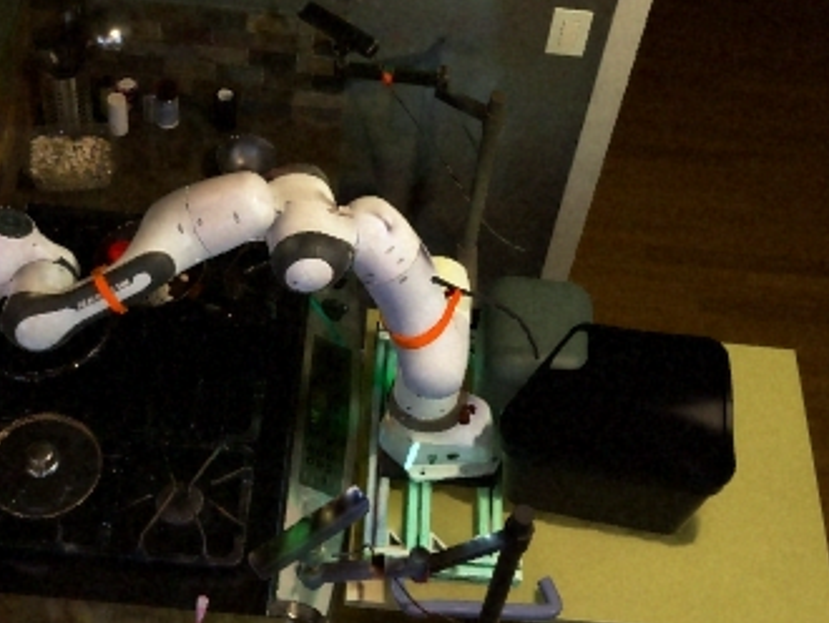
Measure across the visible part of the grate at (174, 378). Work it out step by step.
Actual size ≈ 20.4 cm
Edge pixels: (169, 436), (179, 326)
Apparent size = √((179 − 169)² + (436 − 326)²) = 110 px
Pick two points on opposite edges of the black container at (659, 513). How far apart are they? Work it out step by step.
Actual size ≈ 34.0 cm
Edge pixels: (502, 470), (695, 514)
Apparent size = √((695 − 502)² + (514 − 470)²) = 198 px
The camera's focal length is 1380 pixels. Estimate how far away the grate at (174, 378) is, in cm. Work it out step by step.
Depth = focal length × actual size / apparent size = 1380 × 20.4 / 110 = 255.9 cm
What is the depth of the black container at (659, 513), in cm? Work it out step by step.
Depth = focal length × actual size / apparent size = 1380 × 34.0 / 198 = 237.0 cm
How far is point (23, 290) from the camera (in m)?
1.963
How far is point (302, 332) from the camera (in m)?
2.554
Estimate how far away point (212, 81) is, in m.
2.848
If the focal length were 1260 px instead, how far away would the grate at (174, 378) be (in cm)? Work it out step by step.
Depth = focal length × actual size / apparent size = 1260 × 20.4 / 110 = 233.7 cm
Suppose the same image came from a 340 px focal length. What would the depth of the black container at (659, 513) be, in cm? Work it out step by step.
Depth = focal length × actual size / apparent size = 340 × 34.0 / 198 = 58.4 cm
